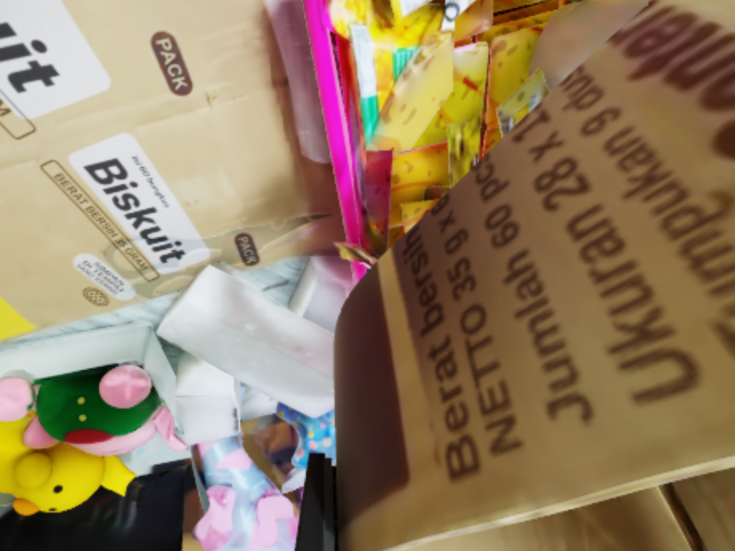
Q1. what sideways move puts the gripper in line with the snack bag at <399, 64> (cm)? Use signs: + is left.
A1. -3.3

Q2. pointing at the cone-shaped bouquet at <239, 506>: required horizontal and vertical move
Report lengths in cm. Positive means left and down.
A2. +8.8, +24.5

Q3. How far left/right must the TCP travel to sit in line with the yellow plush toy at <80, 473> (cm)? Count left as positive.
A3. +23.6

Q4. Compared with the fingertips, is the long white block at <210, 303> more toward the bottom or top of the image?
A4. top

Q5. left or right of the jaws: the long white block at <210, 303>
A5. left

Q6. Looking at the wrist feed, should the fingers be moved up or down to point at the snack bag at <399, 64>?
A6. up

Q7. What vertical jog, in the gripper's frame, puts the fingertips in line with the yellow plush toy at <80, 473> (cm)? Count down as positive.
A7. +20.6

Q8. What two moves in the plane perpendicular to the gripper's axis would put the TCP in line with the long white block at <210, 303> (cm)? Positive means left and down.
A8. +9.8, +3.2

